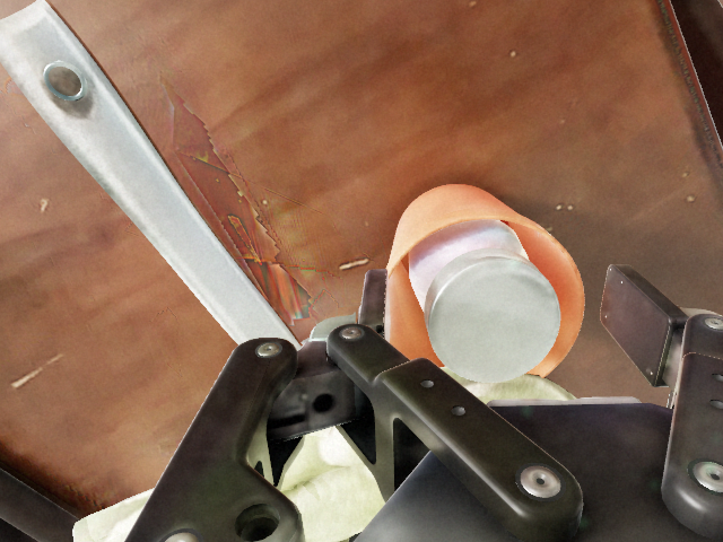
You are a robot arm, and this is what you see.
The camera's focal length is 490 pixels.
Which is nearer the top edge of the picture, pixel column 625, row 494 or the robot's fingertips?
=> The robot's fingertips are nearer the top of the picture than pixel column 625, row 494.
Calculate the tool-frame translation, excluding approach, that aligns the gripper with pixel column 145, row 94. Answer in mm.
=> Go 148 mm to the left and 54 mm up.
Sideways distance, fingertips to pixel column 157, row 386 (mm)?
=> That's 172 mm to the left.
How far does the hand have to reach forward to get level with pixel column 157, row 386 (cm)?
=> 8.8 cm more.
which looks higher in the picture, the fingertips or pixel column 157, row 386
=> The fingertips are higher in the picture.
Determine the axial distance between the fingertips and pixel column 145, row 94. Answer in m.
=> 0.092 m or so.
